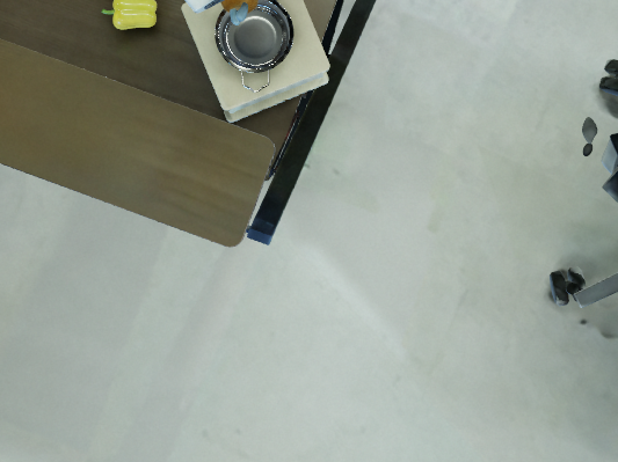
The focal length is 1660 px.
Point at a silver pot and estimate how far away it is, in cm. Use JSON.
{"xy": [263, 42], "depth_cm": 212.7}
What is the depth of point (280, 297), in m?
2.92
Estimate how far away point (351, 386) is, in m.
2.92
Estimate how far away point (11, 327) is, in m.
2.92
